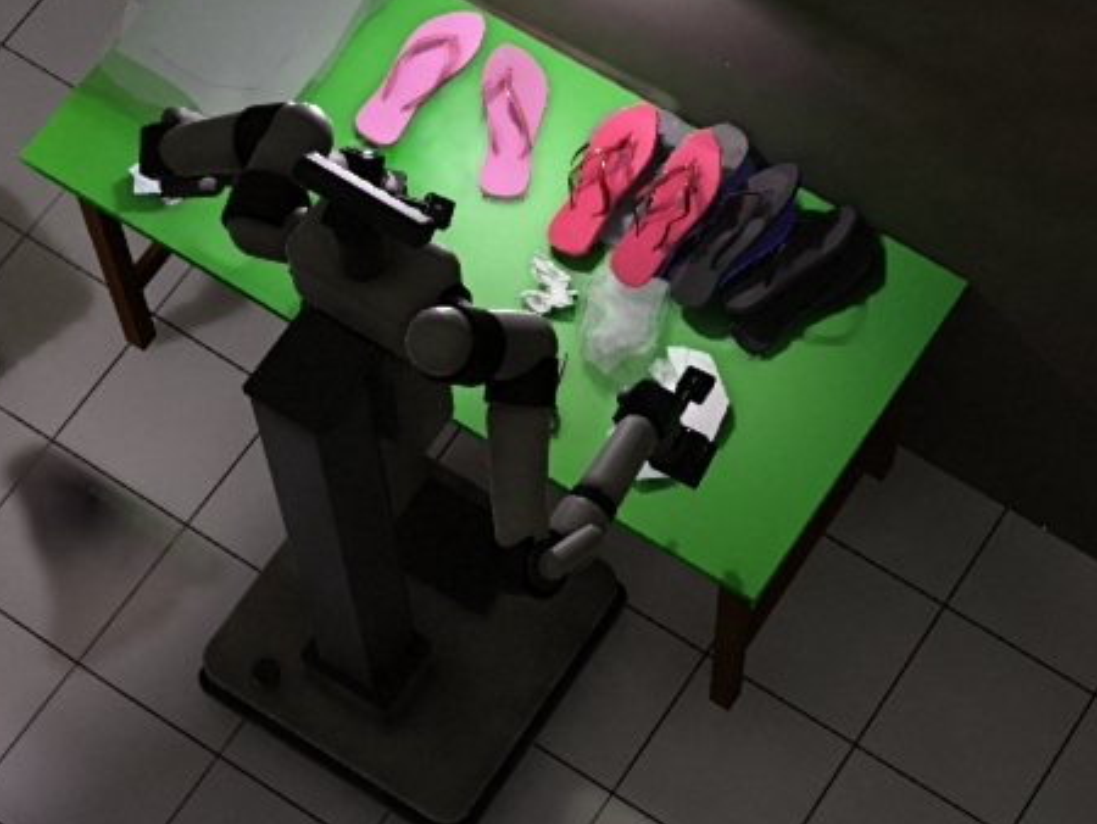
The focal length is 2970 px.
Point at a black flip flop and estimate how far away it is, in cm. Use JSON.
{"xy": [759, 208], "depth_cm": 417.3}
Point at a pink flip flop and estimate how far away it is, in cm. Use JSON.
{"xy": [644, 257], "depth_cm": 417.4}
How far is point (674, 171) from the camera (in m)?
4.149
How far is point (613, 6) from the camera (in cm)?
415.8
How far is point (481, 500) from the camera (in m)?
4.550
